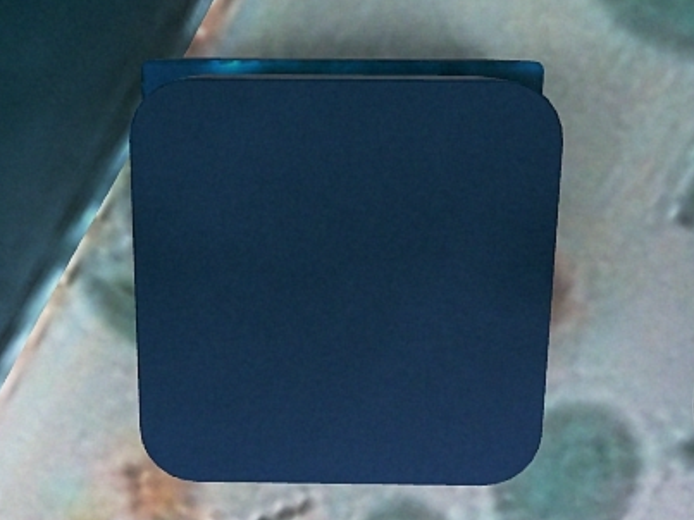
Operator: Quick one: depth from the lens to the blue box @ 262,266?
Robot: It's roughly 12.8 cm from the lens.
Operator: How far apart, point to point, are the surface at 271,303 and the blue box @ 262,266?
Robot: It comes to 0.6 cm.
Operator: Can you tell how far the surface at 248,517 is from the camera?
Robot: It's about 20.3 cm away.
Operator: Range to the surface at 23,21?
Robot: Estimated at 17.9 cm.
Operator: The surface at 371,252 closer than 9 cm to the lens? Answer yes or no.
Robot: no
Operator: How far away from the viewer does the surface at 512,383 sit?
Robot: I'd say 13.3 cm.
